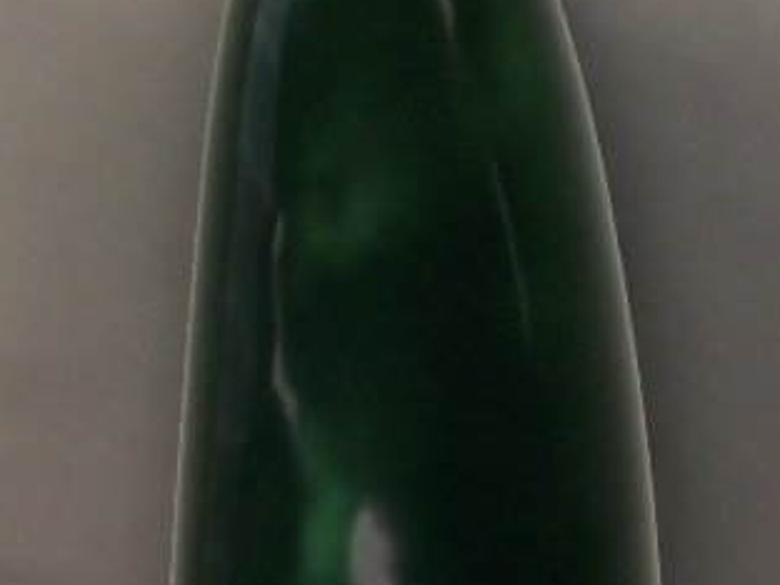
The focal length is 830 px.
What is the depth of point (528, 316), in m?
0.063
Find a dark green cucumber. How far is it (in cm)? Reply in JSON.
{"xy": [333, 518], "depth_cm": 6.1}
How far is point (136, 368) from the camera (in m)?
0.109
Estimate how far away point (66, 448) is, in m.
0.111
